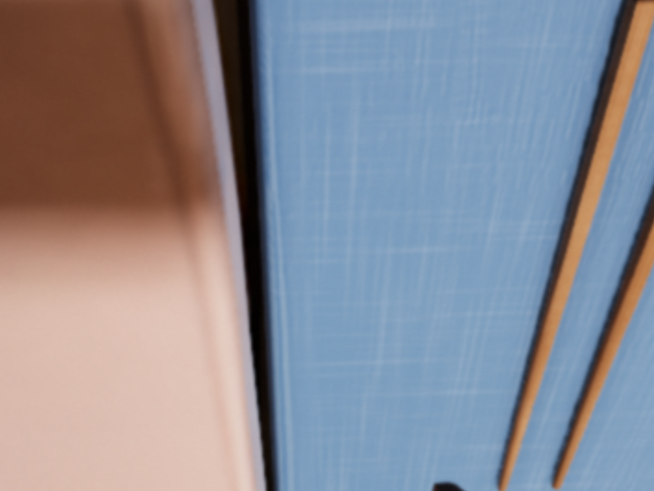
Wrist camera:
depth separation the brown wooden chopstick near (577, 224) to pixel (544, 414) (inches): 3
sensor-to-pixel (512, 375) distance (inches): 12
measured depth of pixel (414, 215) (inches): 10
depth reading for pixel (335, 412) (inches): 13
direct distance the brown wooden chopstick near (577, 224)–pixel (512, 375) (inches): 3
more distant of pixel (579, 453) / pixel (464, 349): pixel (579, 453)
